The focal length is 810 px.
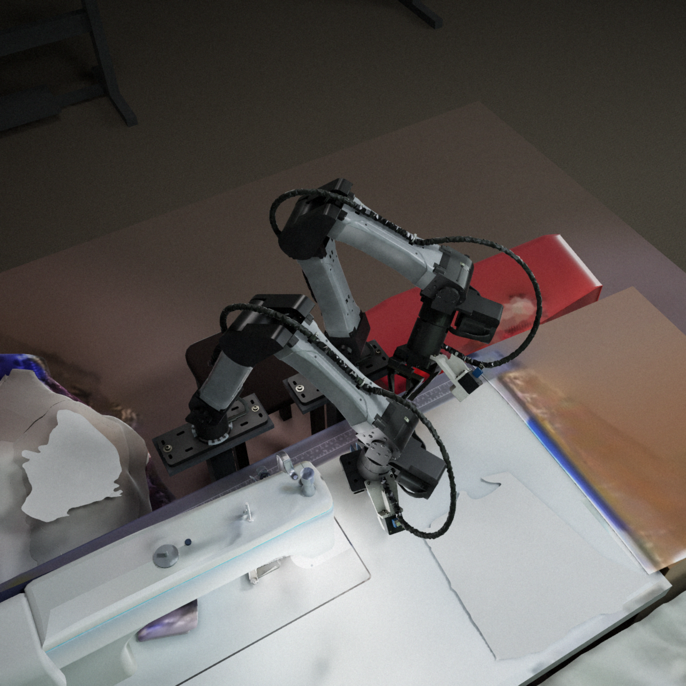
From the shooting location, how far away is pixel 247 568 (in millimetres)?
1159

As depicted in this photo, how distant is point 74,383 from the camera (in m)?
2.507

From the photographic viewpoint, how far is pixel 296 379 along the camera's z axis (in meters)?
1.555

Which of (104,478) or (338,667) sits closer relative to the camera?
(338,667)

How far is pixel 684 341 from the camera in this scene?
1.617 metres

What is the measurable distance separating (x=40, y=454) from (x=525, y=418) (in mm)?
945

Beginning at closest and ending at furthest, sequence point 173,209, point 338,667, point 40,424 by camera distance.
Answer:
point 338,667
point 40,424
point 173,209

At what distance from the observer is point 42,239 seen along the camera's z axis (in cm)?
293.5

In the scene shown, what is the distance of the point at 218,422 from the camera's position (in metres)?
1.376

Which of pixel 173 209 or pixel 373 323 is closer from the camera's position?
pixel 373 323

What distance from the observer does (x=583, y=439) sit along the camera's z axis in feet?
4.821

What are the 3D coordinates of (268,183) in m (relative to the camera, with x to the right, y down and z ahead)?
(-0.288, -0.619, 3.124)

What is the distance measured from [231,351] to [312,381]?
0.126m

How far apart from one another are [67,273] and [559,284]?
1688 mm

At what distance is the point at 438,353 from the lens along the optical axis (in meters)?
1.358

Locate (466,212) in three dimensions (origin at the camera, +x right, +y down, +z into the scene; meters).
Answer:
(0.460, -0.486, 3.000)

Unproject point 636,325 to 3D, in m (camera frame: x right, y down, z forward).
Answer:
(0.601, -0.037, 1.646)

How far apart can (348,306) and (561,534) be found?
52.7 centimetres

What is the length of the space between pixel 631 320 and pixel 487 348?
312mm

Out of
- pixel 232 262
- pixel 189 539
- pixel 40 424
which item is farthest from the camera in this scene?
pixel 232 262

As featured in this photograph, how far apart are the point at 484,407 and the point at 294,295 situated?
538 mm

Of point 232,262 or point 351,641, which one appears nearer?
point 351,641

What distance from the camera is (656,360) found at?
158.6 cm
